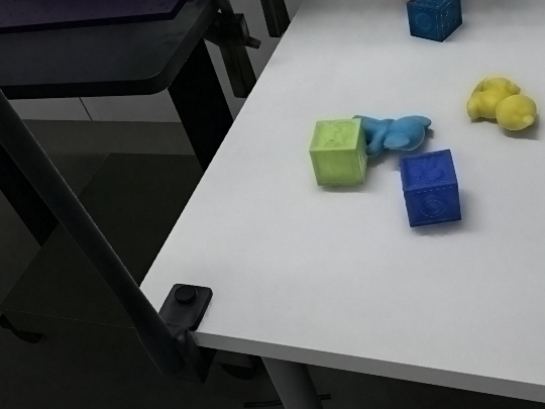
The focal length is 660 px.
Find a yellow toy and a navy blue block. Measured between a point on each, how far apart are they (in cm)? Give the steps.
Yellow toy: pixel (512, 116), depth ≈ 74.4 cm
Navy blue block: pixel (438, 7), depth ≈ 90.5 cm
Offset in the image plane ≈ 16.6 cm
Depth offset = 90.5 - 74.4 = 16.1 cm
Distance = √(offset in the image plane² + depth offset²) = √(16.6² + 16.1²) = 23.1 cm
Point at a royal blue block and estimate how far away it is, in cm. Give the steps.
Position in the image: (432, 173)
Edge pixels: (425, 153), (436, 223)
Apparent span = √((436 - 425)² + (223 - 153)²) = 71 px
Physical span ≈ 7.4 cm
Distance = focal length · physical span / apparent span = 660 · 7.4 / 71 = 68.8 cm
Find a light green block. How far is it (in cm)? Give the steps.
Position in the image: (338, 150)
Edge pixels: (337, 119), (339, 184)
Apparent span = √((339 - 337)² + (184 - 119)²) = 65 px
Physical span ≈ 7.6 cm
Distance = focal length · physical span / apparent span = 660 · 7.6 / 65 = 77.2 cm
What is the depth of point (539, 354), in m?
0.555
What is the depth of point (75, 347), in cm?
165.4
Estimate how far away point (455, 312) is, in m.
0.605
